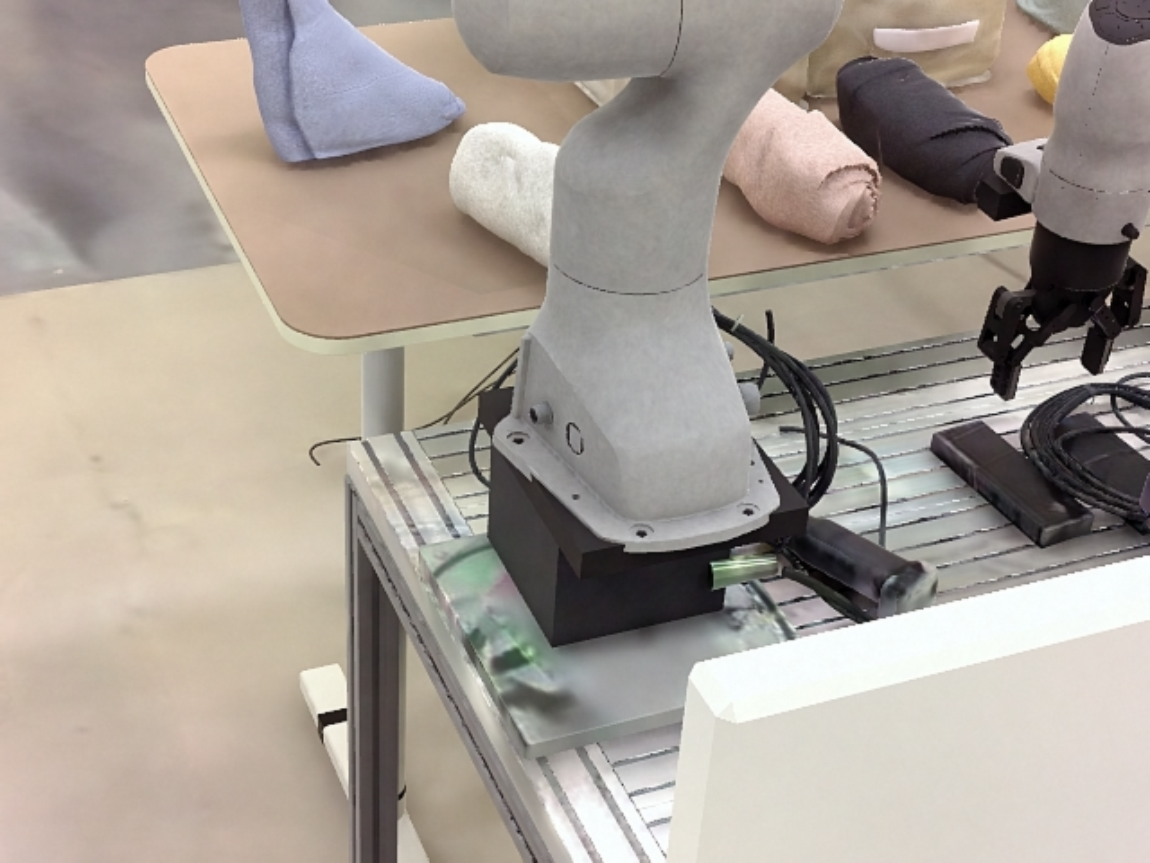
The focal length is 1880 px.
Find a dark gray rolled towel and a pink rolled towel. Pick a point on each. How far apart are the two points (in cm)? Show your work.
Dark gray rolled towel: pixel (955, 142), depth: about 171.5 cm
Pink rolled towel: pixel (816, 200), depth: about 163.0 cm
Gap in the image plane: about 15.1 cm
Depth gap = 171.5 - 163.0 = 8.5 cm
Straight-line distance = sqrt(gap in the image plane^2 + depth gap^2) = sqrt(15.1^2 + 8.5^2) = 17.3 cm
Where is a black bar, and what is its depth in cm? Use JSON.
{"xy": [981, 455], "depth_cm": 162.7}
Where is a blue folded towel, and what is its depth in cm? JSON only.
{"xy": [309, 83], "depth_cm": 168.4}
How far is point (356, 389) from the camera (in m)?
3.06
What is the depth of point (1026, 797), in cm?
67.5
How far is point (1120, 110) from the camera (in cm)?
136.7
